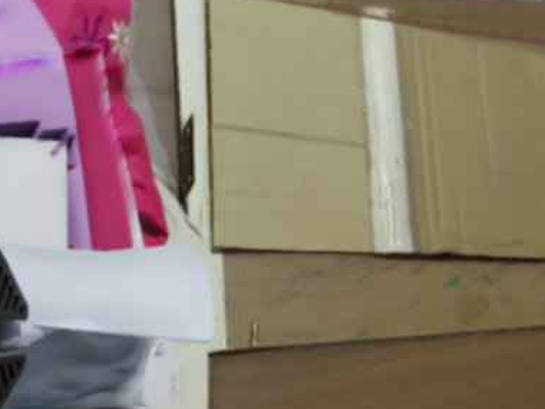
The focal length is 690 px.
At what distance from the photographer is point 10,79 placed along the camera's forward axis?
0.355 m

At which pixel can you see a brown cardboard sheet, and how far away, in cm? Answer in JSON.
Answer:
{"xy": [412, 283], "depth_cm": 53.0}

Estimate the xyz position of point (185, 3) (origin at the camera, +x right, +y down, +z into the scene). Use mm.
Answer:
(-61, -141, 478)

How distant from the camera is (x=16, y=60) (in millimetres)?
358

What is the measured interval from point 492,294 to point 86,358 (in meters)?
0.365

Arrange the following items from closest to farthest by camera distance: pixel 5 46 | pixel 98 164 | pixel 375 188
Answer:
pixel 5 46, pixel 98 164, pixel 375 188

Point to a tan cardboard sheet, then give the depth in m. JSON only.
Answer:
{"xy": [337, 86], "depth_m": 0.524}

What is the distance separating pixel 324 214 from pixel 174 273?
0.266 meters

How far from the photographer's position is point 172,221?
440mm

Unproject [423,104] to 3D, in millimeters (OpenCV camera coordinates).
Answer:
(122, -81, 564)

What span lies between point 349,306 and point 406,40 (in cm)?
22.3

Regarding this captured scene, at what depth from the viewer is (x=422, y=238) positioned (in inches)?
21.14

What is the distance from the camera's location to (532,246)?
0.589 meters

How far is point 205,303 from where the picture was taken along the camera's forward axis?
232 mm

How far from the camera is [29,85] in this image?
1.185ft

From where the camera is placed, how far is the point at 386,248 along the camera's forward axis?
0.518 metres

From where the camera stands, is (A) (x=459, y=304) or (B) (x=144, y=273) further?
(A) (x=459, y=304)

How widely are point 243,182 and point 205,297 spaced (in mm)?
243

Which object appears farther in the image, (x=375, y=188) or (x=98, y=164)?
(x=375, y=188)
